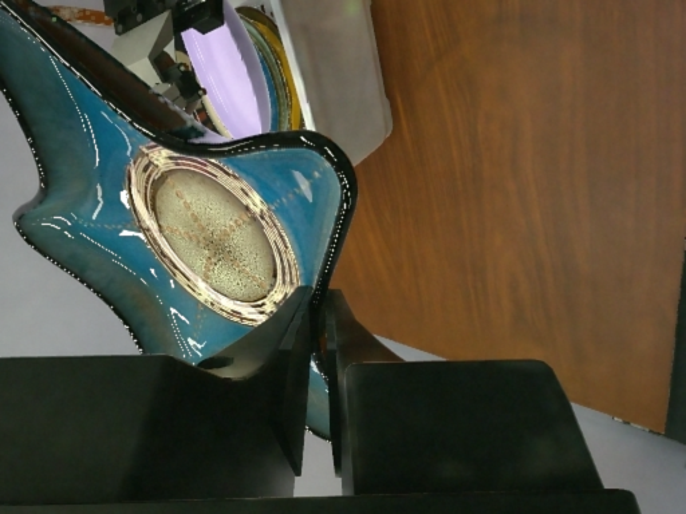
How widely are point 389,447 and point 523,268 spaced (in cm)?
52.4

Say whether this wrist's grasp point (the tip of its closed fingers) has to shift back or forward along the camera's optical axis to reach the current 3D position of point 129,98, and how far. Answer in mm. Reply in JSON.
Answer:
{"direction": "back", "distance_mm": 25}

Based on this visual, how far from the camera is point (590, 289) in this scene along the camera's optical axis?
0.455 meters

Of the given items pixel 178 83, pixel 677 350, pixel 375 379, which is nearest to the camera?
pixel 375 379

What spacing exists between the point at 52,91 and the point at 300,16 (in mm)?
296

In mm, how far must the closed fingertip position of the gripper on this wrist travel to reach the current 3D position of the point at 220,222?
62

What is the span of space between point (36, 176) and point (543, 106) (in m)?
0.700

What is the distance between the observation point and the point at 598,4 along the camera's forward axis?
1.067 ft

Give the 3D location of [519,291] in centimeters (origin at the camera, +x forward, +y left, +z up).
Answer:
(52.3, -24.5, -4.7)

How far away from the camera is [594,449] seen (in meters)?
0.531

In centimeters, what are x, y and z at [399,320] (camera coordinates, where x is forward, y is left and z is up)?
(74.1, -11.2, -12.5)

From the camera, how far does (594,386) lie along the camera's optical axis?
0.518 meters

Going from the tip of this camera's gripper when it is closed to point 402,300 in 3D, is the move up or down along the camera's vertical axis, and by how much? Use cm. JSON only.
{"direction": "down", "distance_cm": 7.1}

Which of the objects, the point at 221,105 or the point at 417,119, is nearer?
the point at 417,119

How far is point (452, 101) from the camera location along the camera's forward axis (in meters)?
0.453

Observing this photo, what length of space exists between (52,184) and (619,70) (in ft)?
1.427

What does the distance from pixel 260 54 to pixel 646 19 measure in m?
0.394

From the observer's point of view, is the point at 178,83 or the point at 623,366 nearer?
the point at 178,83

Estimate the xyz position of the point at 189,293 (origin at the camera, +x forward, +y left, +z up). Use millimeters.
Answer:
(221, 90, -22)

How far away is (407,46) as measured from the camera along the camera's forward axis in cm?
45.6

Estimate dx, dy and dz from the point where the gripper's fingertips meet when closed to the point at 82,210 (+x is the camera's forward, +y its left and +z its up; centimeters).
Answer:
(6.0, 13.3, 3.6)

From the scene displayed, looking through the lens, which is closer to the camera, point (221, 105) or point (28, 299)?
point (221, 105)

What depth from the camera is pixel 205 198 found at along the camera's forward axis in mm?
169

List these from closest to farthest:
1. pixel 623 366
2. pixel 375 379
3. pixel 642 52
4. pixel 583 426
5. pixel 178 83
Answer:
pixel 375 379 < pixel 178 83 < pixel 642 52 < pixel 623 366 < pixel 583 426

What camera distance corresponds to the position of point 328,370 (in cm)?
8.5

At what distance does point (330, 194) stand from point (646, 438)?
25.62 inches

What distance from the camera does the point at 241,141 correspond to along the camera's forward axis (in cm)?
10.0
